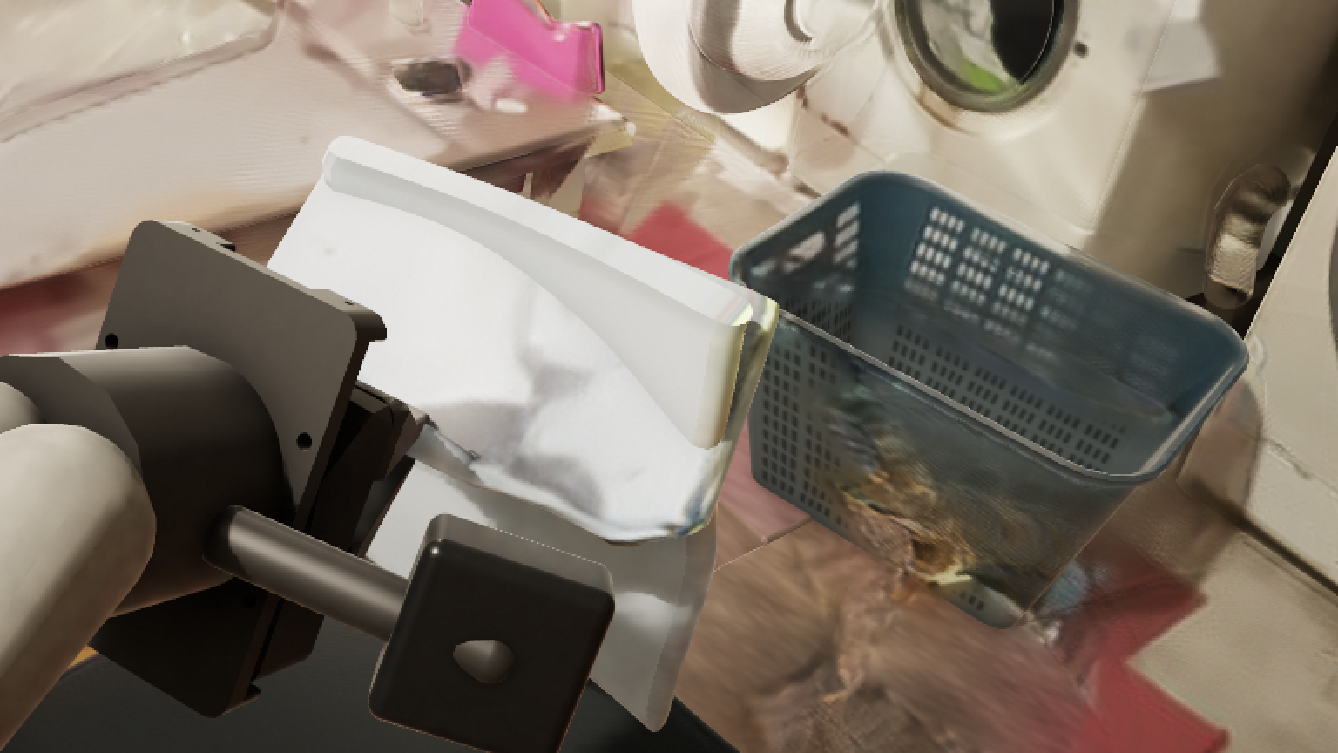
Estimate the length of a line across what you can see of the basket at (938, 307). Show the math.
Real size ≈ 53.9 cm
Edges: (738, 249), (1135, 491)
Size in pixels = sqrt((1135 - 738)^2 + (491 - 249)^2) = 465 px
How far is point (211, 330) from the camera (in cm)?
31.9
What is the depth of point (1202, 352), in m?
1.71
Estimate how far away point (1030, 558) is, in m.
1.55
